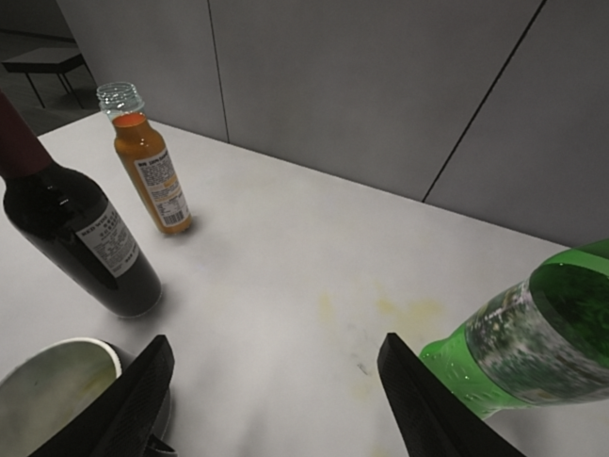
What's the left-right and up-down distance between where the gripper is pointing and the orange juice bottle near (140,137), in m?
left: 0.147 and up: 0.075

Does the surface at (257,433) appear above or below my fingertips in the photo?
below

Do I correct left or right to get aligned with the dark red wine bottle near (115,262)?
left

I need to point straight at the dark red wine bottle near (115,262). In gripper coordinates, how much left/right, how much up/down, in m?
left: 0.142 and down: 0.017

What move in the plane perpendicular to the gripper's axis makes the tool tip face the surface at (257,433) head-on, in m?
left: 0.017 and down: 0.147

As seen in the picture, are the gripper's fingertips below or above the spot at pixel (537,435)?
above

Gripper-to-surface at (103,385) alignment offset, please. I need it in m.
left: 0.161 and down: 0.124

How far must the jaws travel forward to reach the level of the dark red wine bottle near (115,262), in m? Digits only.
0.102

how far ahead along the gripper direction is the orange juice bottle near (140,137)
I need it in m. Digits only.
0.205

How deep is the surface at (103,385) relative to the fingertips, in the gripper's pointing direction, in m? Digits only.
0.058

